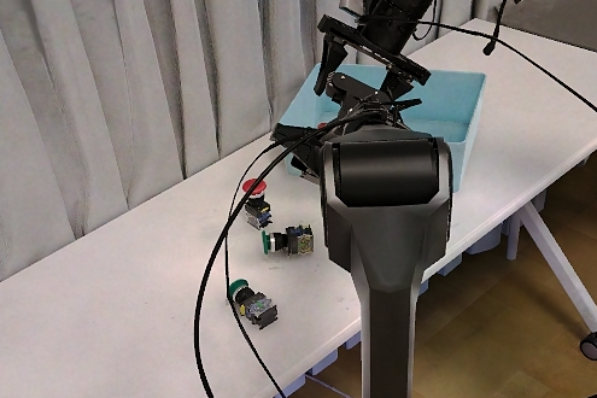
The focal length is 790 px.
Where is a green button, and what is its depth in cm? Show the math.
Position in the image: (292, 238)
Edges: (261, 242), (313, 238)
Size in the image = √((313 - 261)² + (242 - 238)²) = 52 px
Real size ≈ 7.9 cm
Depth = focal length · real size / size in the image = 790 · 7.9 / 52 = 120.0 cm
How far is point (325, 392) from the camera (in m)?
1.95
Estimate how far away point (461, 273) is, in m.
2.23
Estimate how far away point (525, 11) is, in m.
1.81
